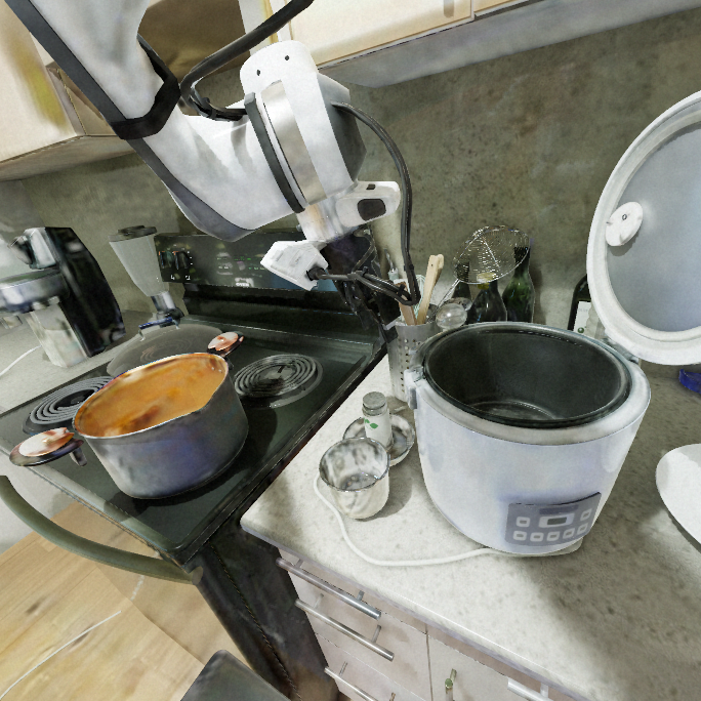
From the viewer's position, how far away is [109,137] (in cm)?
81.1

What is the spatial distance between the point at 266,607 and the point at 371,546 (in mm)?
334

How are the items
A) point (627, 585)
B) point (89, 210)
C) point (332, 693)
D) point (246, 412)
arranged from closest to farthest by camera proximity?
1. point (627, 585)
2. point (246, 412)
3. point (332, 693)
4. point (89, 210)

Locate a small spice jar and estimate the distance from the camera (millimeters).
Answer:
[379,415], 573 millimeters

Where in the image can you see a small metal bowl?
(359, 486)

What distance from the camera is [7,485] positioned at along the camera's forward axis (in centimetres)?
72.8

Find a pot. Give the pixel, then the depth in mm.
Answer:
[178, 398], 698 mm

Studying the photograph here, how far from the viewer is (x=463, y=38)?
18.07 inches

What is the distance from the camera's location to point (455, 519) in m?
0.438

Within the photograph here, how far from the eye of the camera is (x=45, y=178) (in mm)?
1478

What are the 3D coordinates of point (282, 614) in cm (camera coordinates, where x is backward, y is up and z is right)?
(-68.7, -53.6, -13.6)

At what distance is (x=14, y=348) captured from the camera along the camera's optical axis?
4.623 ft

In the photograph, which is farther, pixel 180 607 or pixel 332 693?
pixel 332 693

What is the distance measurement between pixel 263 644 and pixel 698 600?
2.267 ft

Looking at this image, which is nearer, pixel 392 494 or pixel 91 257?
pixel 392 494

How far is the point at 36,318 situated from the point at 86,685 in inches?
47.47

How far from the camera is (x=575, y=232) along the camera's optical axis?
639 millimetres

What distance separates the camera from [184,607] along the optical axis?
0.652 metres

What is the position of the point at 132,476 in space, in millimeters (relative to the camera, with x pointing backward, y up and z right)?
(-506, -182, -313)

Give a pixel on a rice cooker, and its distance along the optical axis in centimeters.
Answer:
[564, 387], 49.2 centimeters

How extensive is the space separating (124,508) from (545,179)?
0.924m
